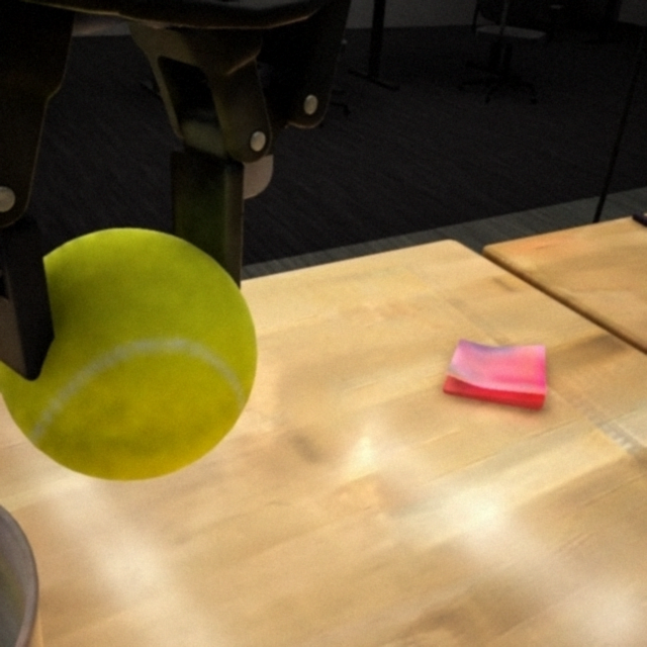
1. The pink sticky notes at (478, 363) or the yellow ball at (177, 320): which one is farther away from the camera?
The pink sticky notes.
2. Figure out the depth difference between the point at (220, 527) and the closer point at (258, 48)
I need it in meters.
0.192 m.
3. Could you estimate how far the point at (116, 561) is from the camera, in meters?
0.323 m.
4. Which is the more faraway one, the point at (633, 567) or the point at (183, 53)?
The point at (633, 567).
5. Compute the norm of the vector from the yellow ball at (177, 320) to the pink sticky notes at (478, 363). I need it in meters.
0.352 m.
